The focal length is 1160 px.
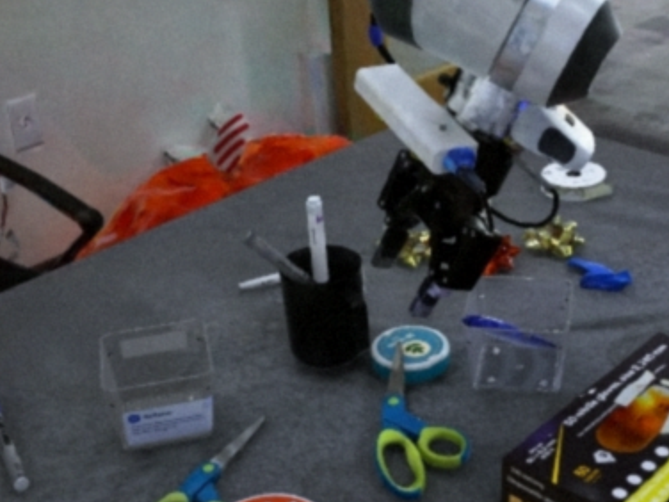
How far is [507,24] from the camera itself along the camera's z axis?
0.798 m

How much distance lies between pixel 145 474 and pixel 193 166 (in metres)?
1.698

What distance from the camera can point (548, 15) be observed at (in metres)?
0.794

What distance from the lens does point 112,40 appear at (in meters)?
2.746

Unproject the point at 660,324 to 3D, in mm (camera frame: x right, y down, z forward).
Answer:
(338, 76, 1200)

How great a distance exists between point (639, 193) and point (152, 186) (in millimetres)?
1420

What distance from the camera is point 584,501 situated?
2.940 ft

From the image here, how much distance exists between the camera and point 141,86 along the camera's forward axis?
2.839 meters

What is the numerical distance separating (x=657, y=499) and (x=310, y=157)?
1.836 meters

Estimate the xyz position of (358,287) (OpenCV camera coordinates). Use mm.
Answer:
(24, 36, 1147)

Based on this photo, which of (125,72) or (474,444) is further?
(125,72)

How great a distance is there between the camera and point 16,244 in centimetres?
251.3

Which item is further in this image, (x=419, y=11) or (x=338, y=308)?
(x=338, y=308)

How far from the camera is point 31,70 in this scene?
2.630m

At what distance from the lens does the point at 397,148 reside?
166.8cm

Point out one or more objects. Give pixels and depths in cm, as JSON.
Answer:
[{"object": "black mug", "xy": [315, 310], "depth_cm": 113.5}, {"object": "gold bow", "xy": [563, 237], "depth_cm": 134.2}, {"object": "clear tray", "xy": [143, 380], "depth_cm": 114.5}]

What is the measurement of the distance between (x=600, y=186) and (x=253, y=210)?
0.447 metres

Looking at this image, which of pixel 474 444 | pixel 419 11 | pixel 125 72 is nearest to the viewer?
pixel 419 11
